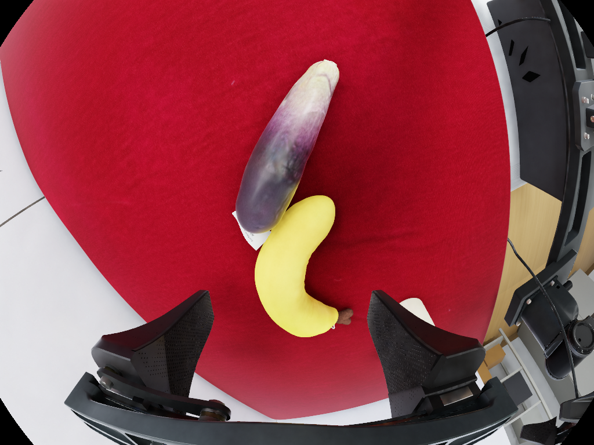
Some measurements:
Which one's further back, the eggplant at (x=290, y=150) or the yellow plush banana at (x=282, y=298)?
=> The yellow plush banana.
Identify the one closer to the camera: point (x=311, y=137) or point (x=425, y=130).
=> Point (x=311, y=137).
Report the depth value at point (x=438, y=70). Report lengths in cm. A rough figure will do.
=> 17cm.
